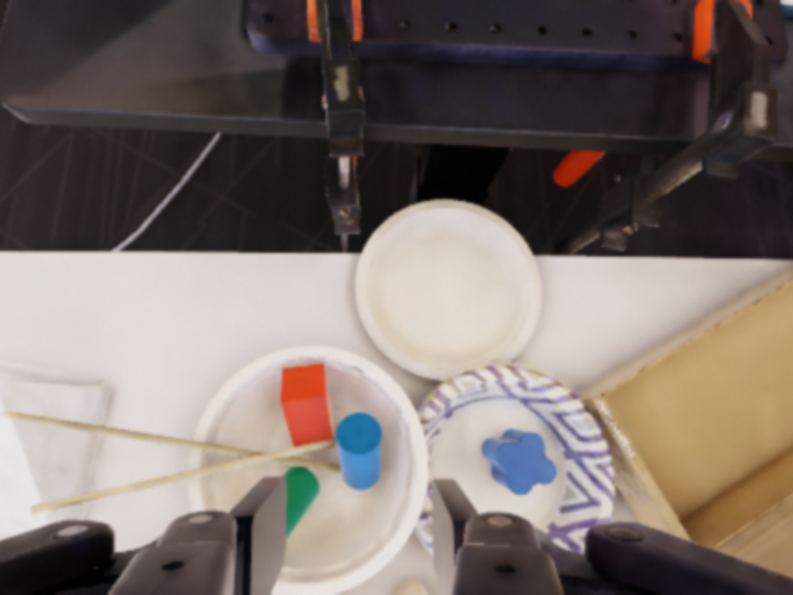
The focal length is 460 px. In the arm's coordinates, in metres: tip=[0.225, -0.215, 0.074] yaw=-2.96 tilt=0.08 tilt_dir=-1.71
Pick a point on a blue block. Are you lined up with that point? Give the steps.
Blue block: at (352, 437)
Spot straight below the gripper: (359, 447)
Error right in the image ≈ -0.004 m
Error up in the image ≈ 0.006 m
Image right, in the arm's axes = (cos(yaw), sin(yaw)) = (cos(-2.96), sin(-2.96)) = (-0.984, -0.181)
Image up, in the arm's axes = (-sin(yaw), cos(yaw)) = (0.181, -0.984)
Move = error right × image right + error up × image up = -0.004 × (-0.984, -0.181) + 0.006 × (0.181, -0.984) = (0.005, -0.005) m
Goal = tip + move = (0.225, -0.215) + (0.005, -0.005) = (0.230, -0.220) m
Length of the move = √(0.005² + (-0.005)²) = 0.007 m
Lined up (within 0.02 m)? 0.007 < 0.02, so yes
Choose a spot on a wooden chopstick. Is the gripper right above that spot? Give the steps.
Wooden chopstick: at (309, 447)
Spot straight below the gripper: (359, 447)
Error right in the image ≈ -0.034 m
Error up in the image ≈ -0.003 m
Image right, in the arm's axes = (cos(yaw), sin(yaw)) = (cos(-2.96), sin(-2.96)) = (-0.984, -0.181)
Image up, in the arm's axes = (-sin(yaw), cos(yaw)) = (0.181, -0.984)
Move = error right × image right + error up × image up = -0.034 × (-0.984, -0.181) + (-0.003) × (0.181, -0.984) = (0.033, 0.009) m
Goal = tip + move = (0.225, -0.215) + (0.033, 0.009) = (0.258, -0.206) m
Length of the move = √(0.033² + 0.009²) = 0.034 m
Lined up (within 0.02 m)? 0.034 ≥ 0.02, so no
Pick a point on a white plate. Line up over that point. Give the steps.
White plate: at (425, 296)
Spot straight below the gripper: (359, 447)
Error right in the image ≈ 0.054 m
Error up in the image ≈ 0.113 m
Image right, in the arm's axes = (cos(yaw), sin(yaw)) = (cos(-2.96), sin(-2.96)) = (-0.984, -0.181)
Image up, in the arm's axes = (-sin(yaw), cos(yaw)) = (0.181, -0.984)
Move = error right × image right + error up × image up = 0.054 × (-0.984, -0.181) + 0.113 × (0.181, -0.984) = (-0.033, -0.121) m
Goal = tip + move = (0.225, -0.215) + (-0.033, -0.121) = (0.192, -0.336) m
Length of the move = √((-0.033)² + (-0.121)²) = 0.125 m
Lined up before the move (within 0.02 m)? 0.125 ≥ 0.02, so no
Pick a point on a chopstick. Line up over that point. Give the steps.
Chopstick: at (4, 413)
Spot straight below the gripper: (359, 447)
Error right in the image ≈ -0.187 m
Error up in the image ≈ 0.022 m
Image right, in the arm's axes = (cos(yaw), sin(yaw)) = (cos(-2.96), sin(-2.96)) = (-0.984, -0.181)
Image up, in the arm's axes = (-sin(yaw), cos(yaw)) = (0.181, -0.984)
Move = error right × image right + error up × image up = -0.187 × (-0.984, -0.181) + 0.022 × (0.181, -0.984) = (0.188, 0.012) m
Goal = tip + move = (0.225, -0.215) + (0.188, 0.012) = (0.413, -0.203) m
Length of the move = √(0.188² + 0.012²) = 0.188 m
Lined up before the move (within 0.02 m)? 0.188 ≥ 0.02, so no
